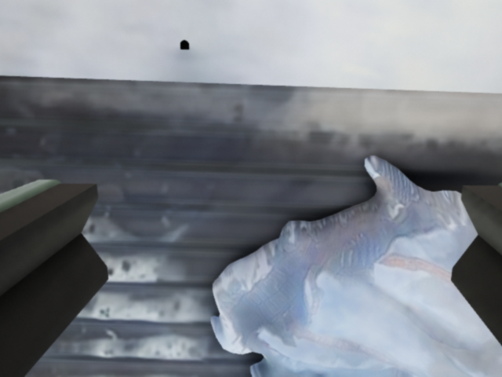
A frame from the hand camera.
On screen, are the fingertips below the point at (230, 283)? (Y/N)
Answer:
N
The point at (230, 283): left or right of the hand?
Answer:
left
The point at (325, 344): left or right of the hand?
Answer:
right
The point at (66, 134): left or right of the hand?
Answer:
left
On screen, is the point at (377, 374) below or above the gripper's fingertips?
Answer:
below
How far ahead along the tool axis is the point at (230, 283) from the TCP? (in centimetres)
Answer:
8.6
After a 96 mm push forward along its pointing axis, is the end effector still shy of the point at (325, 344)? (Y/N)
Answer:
N
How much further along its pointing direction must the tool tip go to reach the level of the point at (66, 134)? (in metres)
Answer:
0.114
